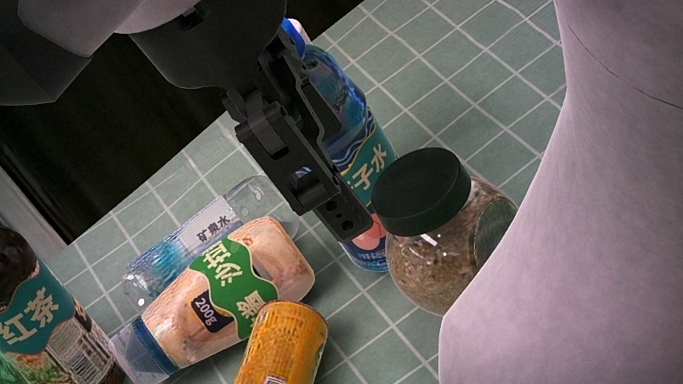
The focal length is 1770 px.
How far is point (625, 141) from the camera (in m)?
0.46
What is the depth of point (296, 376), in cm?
114.6
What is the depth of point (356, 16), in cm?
146.7
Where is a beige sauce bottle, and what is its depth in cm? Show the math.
Position in the image: (244, 282)
Edge pixels: (122, 368), (295, 244)
Apparent size = √((295 − 122)² + (368 − 244)²) = 213 px
Real size ≈ 14.6 cm
Depth = focal length × real size ÷ apparent size = 1770 × 14.6 ÷ 213 = 121.3 cm
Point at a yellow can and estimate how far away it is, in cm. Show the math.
Position in the image: (296, 346)
Edge pixels: (250, 337), (320, 359)
Apparent size = √((320 − 250)² + (359 − 337)²) = 73 px
Real size ≈ 4.9 cm
Depth = focal length × real size ÷ apparent size = 1770 × 4.9 ÷ 73 = 118.8 cm
